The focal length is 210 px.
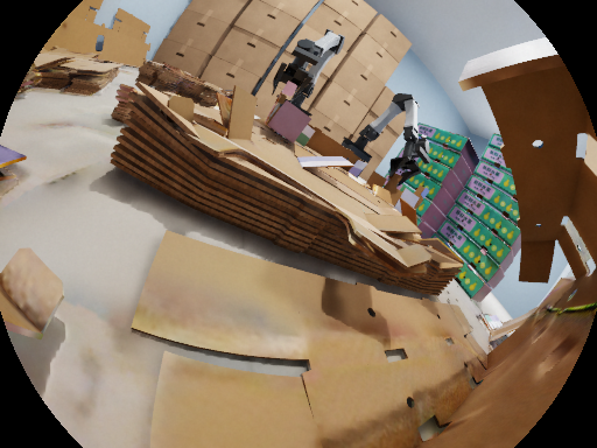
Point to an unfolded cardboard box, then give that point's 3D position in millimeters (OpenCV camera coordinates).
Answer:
(317, 161), at (40, -128, 427)

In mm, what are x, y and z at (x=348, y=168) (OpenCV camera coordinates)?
(226, -252, 935)

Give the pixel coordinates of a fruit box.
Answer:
(457,160)

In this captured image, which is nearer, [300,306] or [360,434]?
[360,434]

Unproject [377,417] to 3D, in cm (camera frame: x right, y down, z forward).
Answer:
(5.4, 13.3, 9.8)

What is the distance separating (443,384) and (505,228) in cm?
89.9

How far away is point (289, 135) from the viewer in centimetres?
52.5

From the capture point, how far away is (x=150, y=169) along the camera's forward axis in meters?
0.161

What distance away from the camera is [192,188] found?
0.180m

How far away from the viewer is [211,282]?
12.9cm

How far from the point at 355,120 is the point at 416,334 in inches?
101.20

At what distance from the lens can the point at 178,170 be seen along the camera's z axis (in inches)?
6.65

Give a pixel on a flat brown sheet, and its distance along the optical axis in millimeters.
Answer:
(244, 132), 327 millimeters

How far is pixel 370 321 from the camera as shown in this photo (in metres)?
0.185

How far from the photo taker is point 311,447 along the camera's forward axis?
6.7cm

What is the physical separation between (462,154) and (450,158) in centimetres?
6.6

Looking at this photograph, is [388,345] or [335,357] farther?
[388,345]

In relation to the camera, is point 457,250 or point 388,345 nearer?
point 388,345

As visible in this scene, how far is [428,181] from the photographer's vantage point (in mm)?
912

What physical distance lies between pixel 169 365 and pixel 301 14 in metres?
2.680
